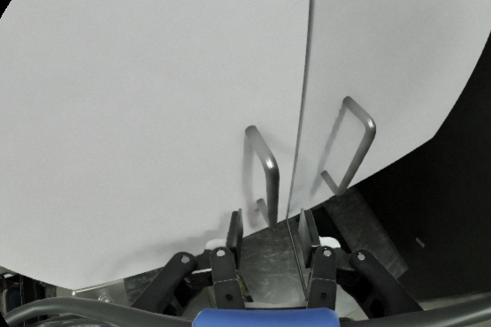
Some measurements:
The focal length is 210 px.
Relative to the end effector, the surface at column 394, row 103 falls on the right.
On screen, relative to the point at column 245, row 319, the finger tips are higher.
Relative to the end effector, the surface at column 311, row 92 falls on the right.
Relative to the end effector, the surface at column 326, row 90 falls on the right.
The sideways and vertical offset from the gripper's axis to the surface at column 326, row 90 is 3.4 cm right and 9.1 cm up.
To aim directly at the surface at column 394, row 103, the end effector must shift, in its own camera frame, up.
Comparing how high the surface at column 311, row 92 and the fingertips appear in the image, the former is higher.
